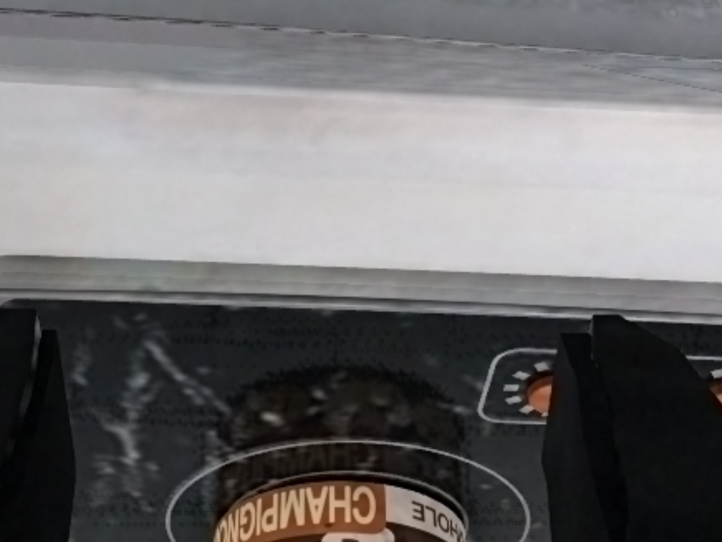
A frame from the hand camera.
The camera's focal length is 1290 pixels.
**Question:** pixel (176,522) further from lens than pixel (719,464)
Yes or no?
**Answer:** Yes

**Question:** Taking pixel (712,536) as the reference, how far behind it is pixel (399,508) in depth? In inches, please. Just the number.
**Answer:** 7.6

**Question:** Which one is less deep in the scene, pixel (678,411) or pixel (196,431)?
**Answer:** pixel (678,411)

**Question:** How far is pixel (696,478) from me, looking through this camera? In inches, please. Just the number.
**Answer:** 4.5

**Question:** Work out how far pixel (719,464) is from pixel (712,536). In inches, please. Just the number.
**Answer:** 0.4

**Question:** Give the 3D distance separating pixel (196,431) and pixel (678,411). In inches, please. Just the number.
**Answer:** 7.0

